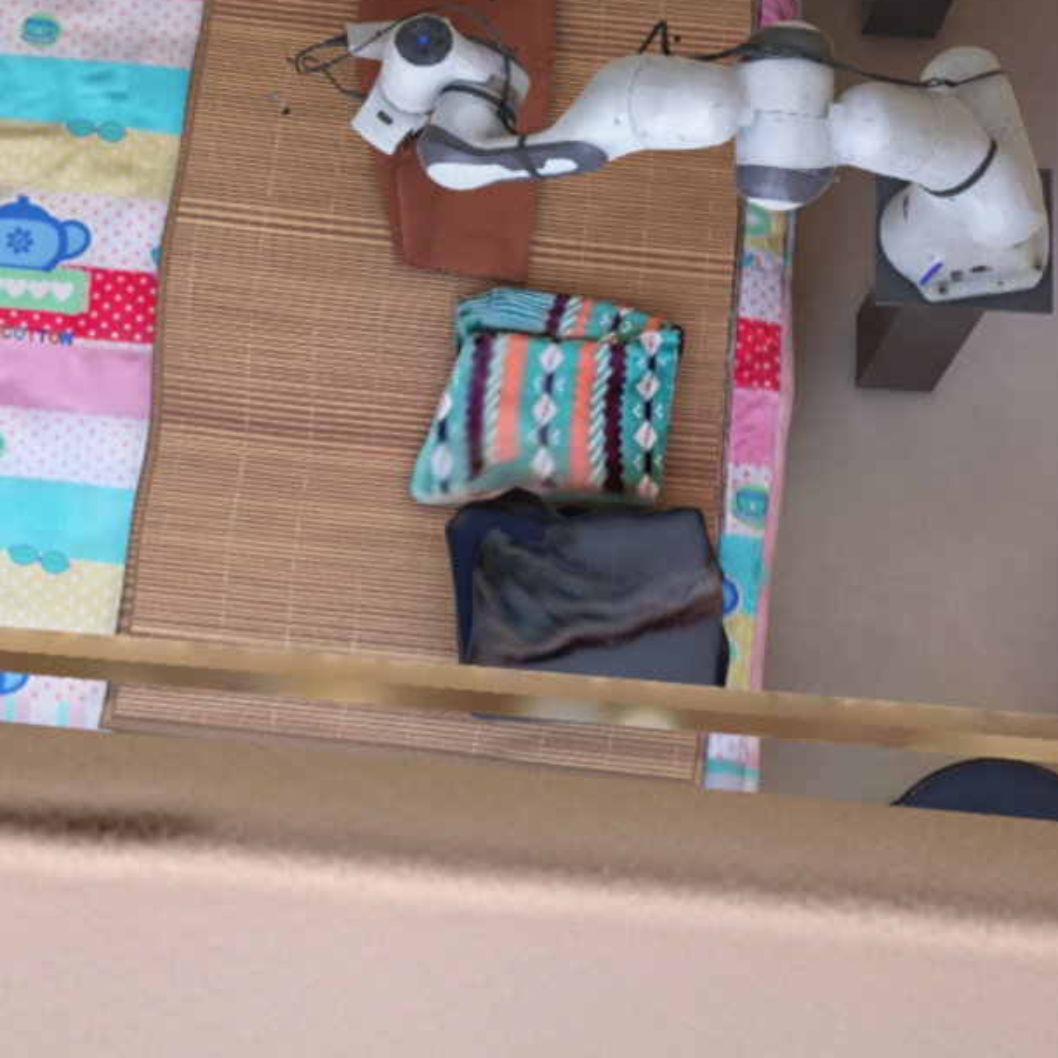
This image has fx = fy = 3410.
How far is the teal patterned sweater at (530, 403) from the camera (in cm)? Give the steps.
True span ≈ 29.5 cm
Edge pixels: (443, 392), (670, 422)
Apparent span = √((670 - 443)² + (422 - 392)²) = 229 px
Distance from the camera = focal length · true span / apparent span = 3410 · 29.5 / 229 = 439.3 cm
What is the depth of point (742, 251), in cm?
449.7
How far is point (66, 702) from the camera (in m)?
4.27
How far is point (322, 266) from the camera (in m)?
4.46
